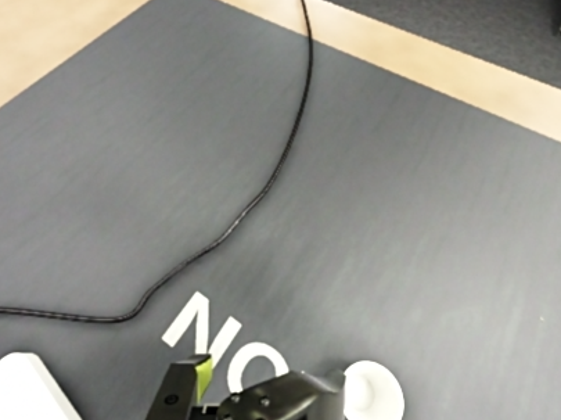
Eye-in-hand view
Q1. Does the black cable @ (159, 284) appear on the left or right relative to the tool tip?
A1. left

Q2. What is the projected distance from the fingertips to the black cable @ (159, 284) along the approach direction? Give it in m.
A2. 0.086 meters

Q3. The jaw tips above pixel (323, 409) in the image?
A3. yes

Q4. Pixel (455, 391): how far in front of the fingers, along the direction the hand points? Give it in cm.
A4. 5.7 centimeters

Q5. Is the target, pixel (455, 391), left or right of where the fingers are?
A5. right

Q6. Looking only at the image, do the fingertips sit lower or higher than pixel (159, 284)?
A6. lower

